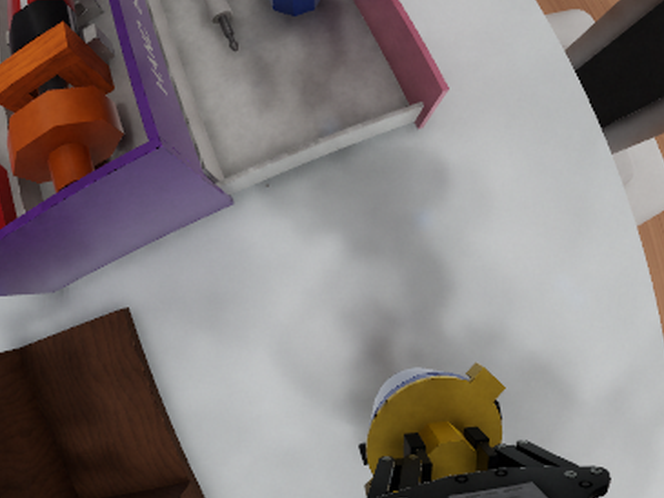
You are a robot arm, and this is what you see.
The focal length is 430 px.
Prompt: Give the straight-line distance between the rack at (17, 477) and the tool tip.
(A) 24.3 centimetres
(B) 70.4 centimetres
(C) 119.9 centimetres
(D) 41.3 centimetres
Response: A

